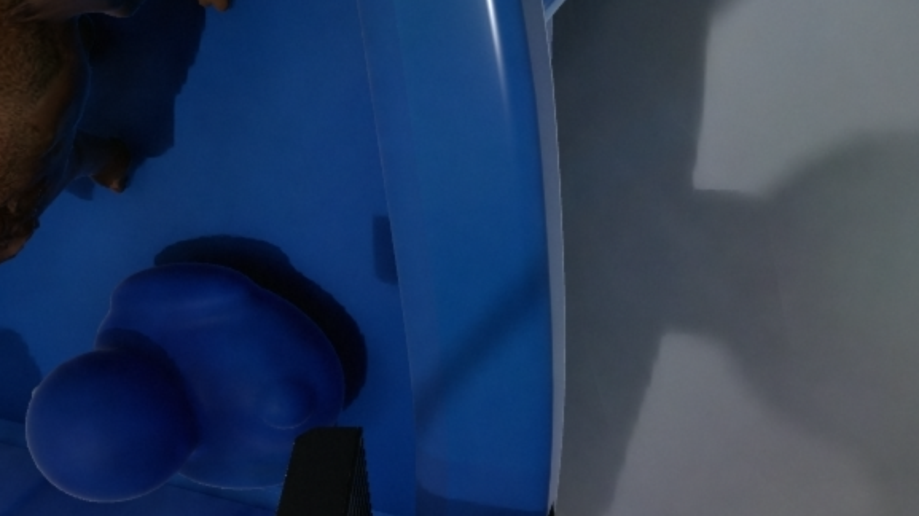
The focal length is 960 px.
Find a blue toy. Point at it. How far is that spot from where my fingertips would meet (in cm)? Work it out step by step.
Where the fingertips would meet: pixel (425, 488), depth ≈ 12.1 cm
Blue toy: pixel (203, 354), depth ≈ 17.0 cm
Forward = object depth − fingertip depth = 17.0 − 12.1 = 4.9 cm
Right of the fingertips ≈ -4.3 cm
Down from the fingertips ≈ -1.5 cm
Distance = √(forward² + right² + down²) = √(4.9² + (-4.3)² + (-1.5)²) = 6.7 cm
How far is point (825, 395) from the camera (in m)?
0.180
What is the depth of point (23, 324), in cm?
21.5
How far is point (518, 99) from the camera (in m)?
0.079
